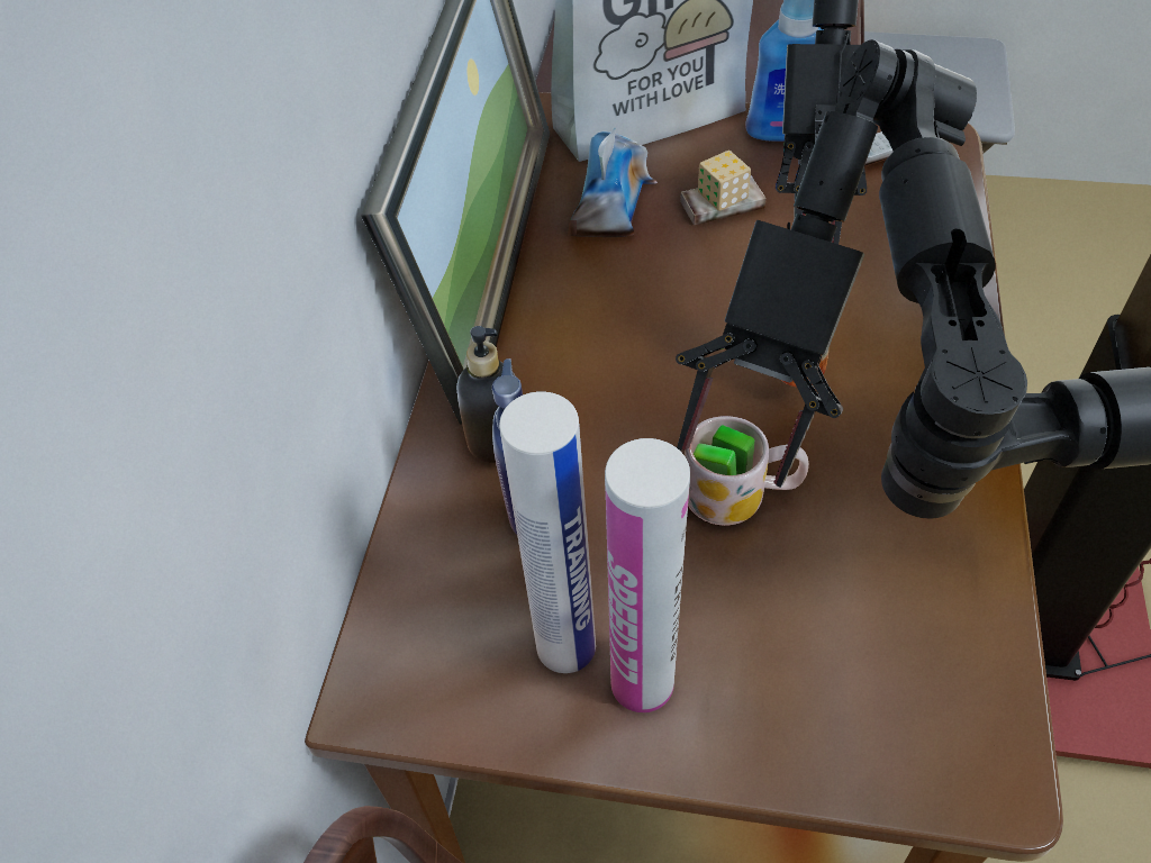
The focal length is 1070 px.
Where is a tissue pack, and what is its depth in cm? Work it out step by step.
Position in the image: (600, 207)
Endpoints: (604, 236), (629, 139)
Span in pixels = sqrt((629 - 604)^2 + (236 - 139)^2) = 100 px
Actual span ≈ 15.7 cm
Distance = focal length * actual span / span in pixels = 1070 * 15.7 / 100 = 168.0 cm
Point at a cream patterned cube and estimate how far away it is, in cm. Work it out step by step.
Position in the image: (716, 181)
Endpoints: (699, 192), (749, 168)
Span in pixels = sqrt((749 - 699)^2 + (192 - 168)^2) = 55 px
Actual span ≈ 8.8 cm
Distance = focal length * actual span / span in pixels = 1070 * 8.8 / 55 = 171.2 cm
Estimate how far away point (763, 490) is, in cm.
128.9
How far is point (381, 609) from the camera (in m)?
1.248
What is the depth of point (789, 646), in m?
1.194
